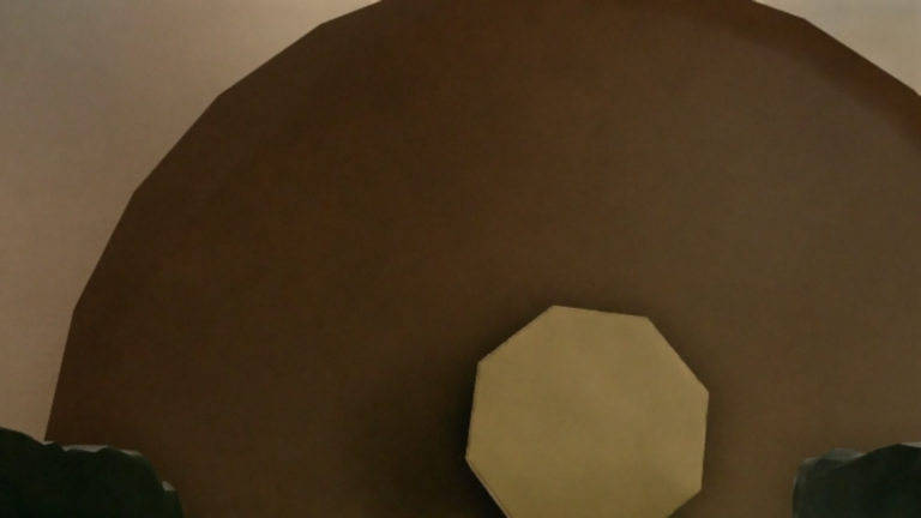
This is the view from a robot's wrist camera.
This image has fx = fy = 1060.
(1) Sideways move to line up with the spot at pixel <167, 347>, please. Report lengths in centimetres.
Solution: left by 3.3 cm
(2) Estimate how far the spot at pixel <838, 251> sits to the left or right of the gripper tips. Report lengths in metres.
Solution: right by 0.039 m
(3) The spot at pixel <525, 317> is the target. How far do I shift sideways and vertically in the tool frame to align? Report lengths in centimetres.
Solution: right by 0.6 cm and down by 1.2 cm
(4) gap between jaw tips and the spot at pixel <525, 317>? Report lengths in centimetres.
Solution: 3.9 cm
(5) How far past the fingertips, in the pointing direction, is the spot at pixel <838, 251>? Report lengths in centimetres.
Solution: 4.1 cm
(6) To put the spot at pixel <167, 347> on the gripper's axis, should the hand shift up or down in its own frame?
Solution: down
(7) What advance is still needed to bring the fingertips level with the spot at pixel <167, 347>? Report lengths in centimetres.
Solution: 3.6 cm
